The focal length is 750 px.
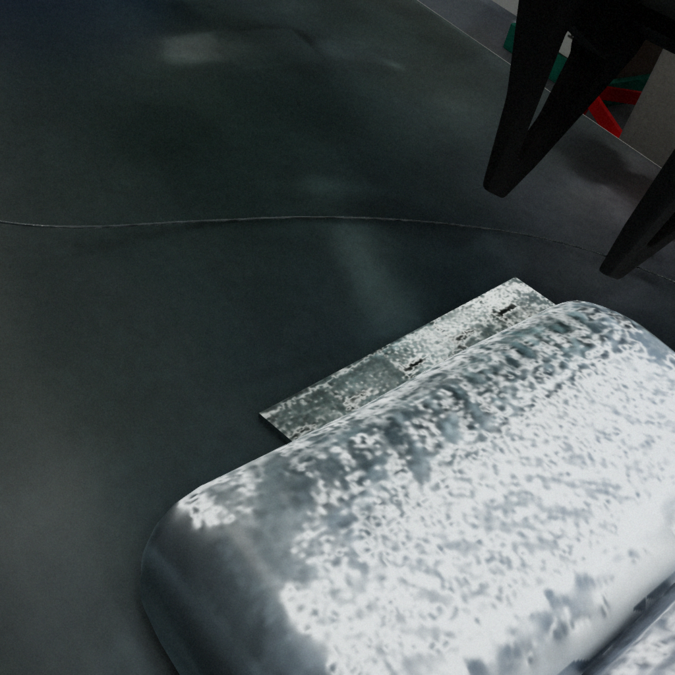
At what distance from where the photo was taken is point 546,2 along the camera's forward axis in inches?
9.35

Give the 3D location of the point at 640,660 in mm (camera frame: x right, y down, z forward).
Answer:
(59, 63, 146)

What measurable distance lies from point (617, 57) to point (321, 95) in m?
0.161

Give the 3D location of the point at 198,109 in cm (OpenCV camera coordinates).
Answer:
(-6.6, -10.8, 35.6)

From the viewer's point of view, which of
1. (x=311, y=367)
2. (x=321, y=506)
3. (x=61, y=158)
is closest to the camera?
(x=321, y=506)

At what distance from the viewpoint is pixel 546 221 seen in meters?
0.344

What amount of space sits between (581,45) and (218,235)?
152 millimetres

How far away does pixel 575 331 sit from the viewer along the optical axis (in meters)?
0.226

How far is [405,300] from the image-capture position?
0.932 ft

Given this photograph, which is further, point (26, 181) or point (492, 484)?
point (26, 181)

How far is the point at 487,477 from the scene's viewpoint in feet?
0.576

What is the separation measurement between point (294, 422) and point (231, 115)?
18.9 cm

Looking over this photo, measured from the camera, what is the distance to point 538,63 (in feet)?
0.803

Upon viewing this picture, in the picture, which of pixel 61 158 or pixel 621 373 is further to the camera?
pixel 61 158

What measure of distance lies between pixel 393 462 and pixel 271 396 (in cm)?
7.3

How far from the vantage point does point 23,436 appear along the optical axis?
210mm

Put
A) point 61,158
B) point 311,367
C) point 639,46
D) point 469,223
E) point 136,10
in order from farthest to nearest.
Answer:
1. point 136,10
2. point 469,223
3. point 61,158
4. point 639,46
5. point 311,367

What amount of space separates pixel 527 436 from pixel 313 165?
192 mm

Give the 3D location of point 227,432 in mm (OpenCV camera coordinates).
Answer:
(-33, 28, 224)

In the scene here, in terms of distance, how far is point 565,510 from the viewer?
17.4cm

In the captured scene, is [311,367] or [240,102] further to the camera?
[240,102]

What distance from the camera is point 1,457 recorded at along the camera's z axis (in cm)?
20.4

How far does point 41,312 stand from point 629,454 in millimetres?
182
